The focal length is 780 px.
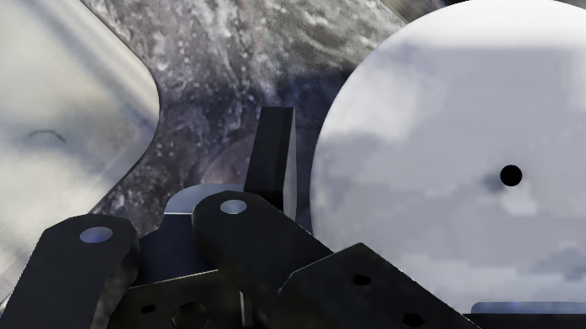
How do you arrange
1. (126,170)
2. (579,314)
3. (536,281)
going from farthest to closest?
1. (126,170)
2. (536,281)
3. (579,314)

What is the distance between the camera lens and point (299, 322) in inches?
3.66

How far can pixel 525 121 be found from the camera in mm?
142

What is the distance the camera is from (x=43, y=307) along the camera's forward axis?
9.6 cm

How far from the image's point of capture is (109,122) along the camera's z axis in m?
0.48

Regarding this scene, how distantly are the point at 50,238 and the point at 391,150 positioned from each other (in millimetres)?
63

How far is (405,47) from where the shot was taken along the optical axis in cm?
14.5

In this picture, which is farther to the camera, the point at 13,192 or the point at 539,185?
the point at 13,192

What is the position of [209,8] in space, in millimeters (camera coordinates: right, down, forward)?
(-35, -67, 337)

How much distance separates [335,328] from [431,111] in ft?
0.22

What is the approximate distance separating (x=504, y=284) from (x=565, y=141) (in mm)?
29

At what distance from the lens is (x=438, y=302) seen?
86 millimetres

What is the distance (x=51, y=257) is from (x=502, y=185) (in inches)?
3.13

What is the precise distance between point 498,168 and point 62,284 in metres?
0.08

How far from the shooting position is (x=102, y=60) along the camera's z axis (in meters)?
0.48

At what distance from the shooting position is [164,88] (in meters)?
0.34

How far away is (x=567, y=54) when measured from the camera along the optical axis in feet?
0.47

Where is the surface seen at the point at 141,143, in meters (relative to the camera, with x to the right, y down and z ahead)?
(-0.092, -0.013, 0.482)

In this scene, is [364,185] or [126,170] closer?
[364,185]

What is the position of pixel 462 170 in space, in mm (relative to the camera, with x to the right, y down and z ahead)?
(31, 1, 142)

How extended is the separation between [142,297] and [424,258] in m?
0.06

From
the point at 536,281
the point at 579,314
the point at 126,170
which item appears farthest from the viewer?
the point at 126,170

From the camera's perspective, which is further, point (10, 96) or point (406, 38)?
point (10, 96)
